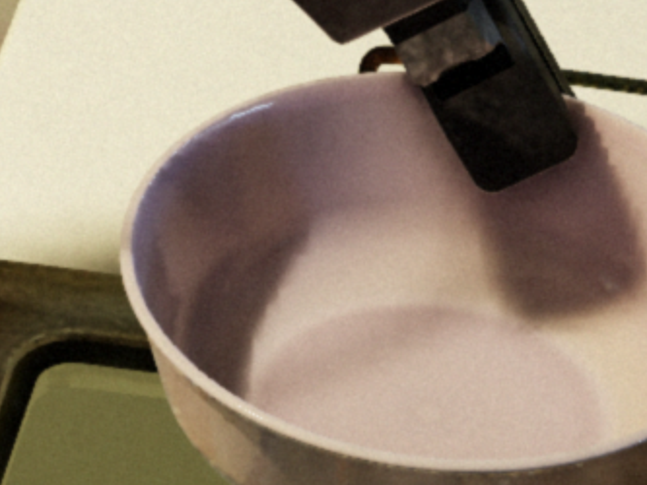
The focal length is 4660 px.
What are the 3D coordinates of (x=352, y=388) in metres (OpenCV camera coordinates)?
(0.005, 0.027, 0.866)

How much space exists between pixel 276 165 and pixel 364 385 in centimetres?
4.6

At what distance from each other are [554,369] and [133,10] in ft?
1.399

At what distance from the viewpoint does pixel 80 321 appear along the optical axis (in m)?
1.063

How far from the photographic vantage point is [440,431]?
0.857 metres

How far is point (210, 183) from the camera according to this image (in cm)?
86.9

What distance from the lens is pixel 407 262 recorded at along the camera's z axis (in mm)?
892

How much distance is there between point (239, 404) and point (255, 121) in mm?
87

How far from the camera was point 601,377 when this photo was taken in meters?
0.873

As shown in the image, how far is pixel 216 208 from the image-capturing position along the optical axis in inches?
34.31

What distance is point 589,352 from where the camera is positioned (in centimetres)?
87.8

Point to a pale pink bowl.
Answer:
(463, 338)

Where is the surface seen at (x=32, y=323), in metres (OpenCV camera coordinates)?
(-0.066, 0.018, 1.061)

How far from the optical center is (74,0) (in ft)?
4.207

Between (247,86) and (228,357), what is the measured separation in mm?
394
